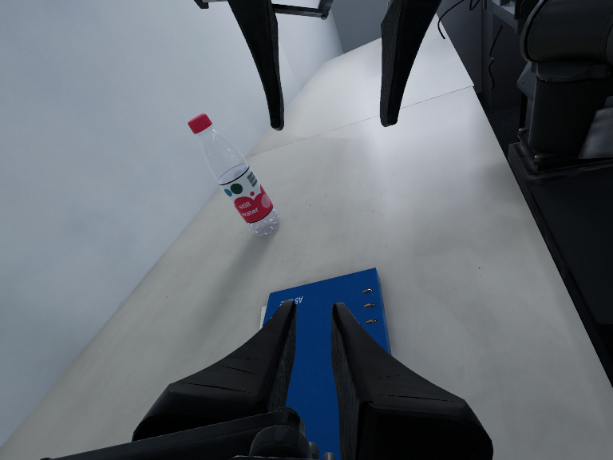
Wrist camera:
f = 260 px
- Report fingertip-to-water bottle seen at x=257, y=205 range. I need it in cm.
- 36.5 cm
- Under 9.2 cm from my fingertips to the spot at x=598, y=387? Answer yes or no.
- No
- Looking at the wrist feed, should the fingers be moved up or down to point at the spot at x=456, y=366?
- Down
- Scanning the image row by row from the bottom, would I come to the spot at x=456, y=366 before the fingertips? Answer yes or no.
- Yes
